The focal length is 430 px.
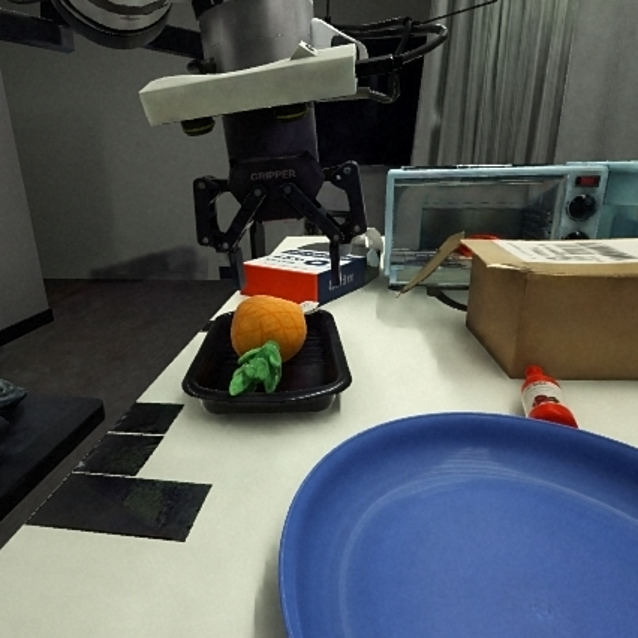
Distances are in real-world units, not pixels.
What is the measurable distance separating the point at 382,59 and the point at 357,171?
100 mm

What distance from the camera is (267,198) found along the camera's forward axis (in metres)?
0.363

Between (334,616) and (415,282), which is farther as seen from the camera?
(415,282)

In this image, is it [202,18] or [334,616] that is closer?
[334,616]

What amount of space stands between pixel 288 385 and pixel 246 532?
18.4cm

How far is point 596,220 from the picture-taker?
684mm

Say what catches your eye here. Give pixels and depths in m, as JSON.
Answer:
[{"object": "pineapple plushie", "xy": [285, 327], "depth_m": 0.435}, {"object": "brown cardboard box", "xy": [520, 294], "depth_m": 0.434}]

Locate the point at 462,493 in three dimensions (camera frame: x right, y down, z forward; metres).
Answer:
(0.091, 0.113, 0.291)

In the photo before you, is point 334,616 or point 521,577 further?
point 521,577

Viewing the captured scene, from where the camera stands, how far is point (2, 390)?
1.485 feet

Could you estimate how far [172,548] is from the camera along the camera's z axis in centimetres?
25.0

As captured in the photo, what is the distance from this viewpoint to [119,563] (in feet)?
0.784

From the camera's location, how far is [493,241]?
1.769 ft

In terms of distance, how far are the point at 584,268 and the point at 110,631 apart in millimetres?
462

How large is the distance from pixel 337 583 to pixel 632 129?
1.862 meters

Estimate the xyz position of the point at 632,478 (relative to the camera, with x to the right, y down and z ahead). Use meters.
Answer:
(0.193, 0.099, 0.286)

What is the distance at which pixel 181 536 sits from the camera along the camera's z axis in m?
0.258

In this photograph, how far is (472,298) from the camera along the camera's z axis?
57.2 cm
